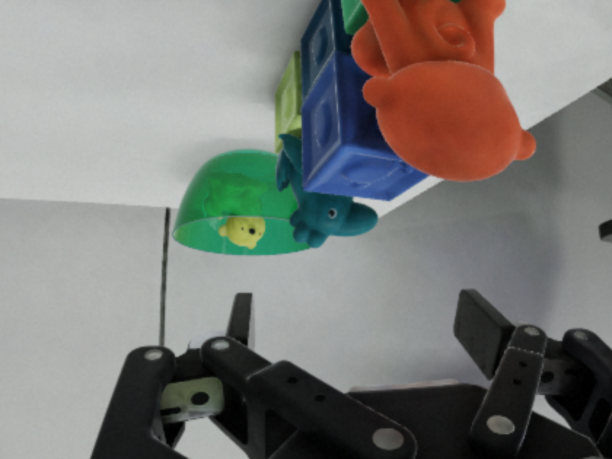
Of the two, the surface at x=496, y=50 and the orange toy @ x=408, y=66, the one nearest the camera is the orange toy @ x=408, y=66.
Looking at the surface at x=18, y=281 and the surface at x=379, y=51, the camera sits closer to the surface at x=379, y=51.
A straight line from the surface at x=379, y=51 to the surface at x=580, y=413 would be 15.4 cm long.
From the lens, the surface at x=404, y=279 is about 65.8 cm away.
